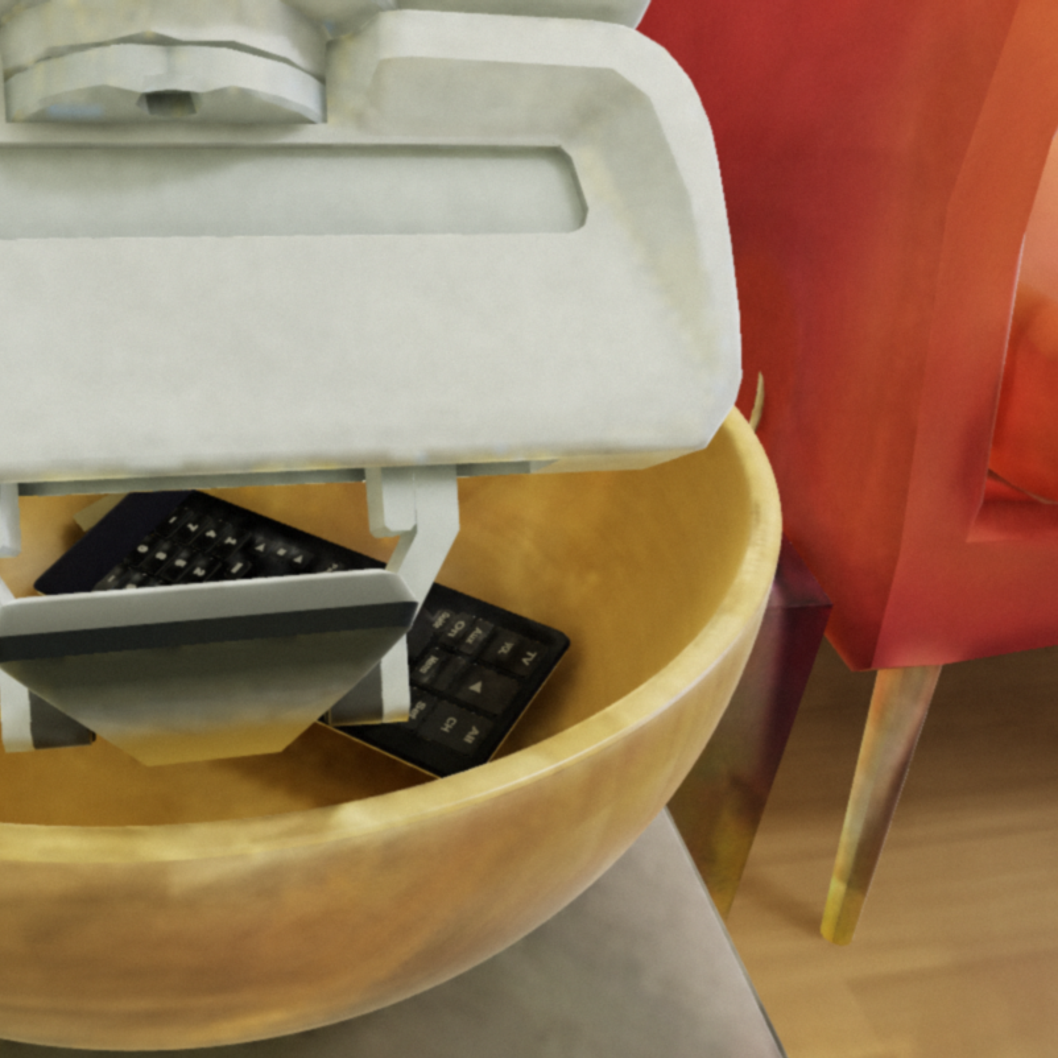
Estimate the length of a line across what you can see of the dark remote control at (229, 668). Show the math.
Physical size ≈ 4.0 cm
Opposite edges: (25, 686), (383, 656)
Size in the image = √((383 − 25)² + (686 − 656)²) = 359 px
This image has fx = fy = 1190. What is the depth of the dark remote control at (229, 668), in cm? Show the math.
Distance = focal length × physical size ÷ size in the image = 1190 × 4.0 ÷ 359 = 13.3 cm
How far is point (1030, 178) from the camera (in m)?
0.582
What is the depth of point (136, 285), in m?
0.199
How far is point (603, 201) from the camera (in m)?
0.213
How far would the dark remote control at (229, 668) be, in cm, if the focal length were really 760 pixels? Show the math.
Distance = focal length × physical size ÷ size in the image = 760 × 4.0 ÷ 359 = 8.5 cm
